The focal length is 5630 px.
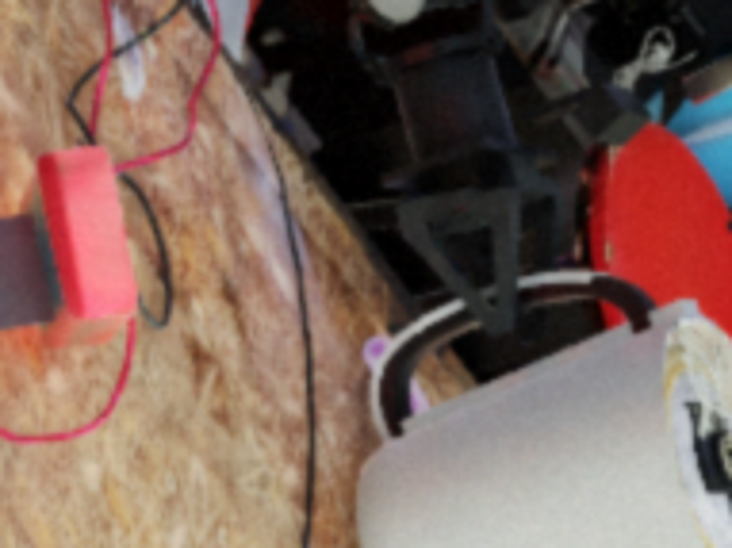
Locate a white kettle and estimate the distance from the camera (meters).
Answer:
(588, 473), 3.001 meters

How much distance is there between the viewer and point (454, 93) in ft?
10.17

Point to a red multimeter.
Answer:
(74, 289)

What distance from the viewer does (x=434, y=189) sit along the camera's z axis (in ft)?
10.30

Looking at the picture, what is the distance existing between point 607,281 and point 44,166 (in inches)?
19.60

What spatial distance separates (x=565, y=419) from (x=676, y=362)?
0.247 ft

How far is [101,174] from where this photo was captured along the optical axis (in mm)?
2667

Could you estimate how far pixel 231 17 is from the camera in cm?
426.2

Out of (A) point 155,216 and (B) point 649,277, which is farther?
(B) point 649,277

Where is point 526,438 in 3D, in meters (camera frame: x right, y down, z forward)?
(0.087, 0.089, 3.029)

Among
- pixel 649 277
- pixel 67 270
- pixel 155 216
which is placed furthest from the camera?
pixel 649 277

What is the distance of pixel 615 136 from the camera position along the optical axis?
3084mm

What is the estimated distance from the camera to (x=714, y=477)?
3.03m

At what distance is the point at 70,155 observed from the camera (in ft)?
8.75

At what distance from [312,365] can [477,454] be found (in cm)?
11.0

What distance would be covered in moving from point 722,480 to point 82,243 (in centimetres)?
51.1

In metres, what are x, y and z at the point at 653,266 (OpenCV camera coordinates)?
(0.223, -0.006, 4.368)

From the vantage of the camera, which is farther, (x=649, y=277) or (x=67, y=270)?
(x=649, y=277)

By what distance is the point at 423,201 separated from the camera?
10.111 feet
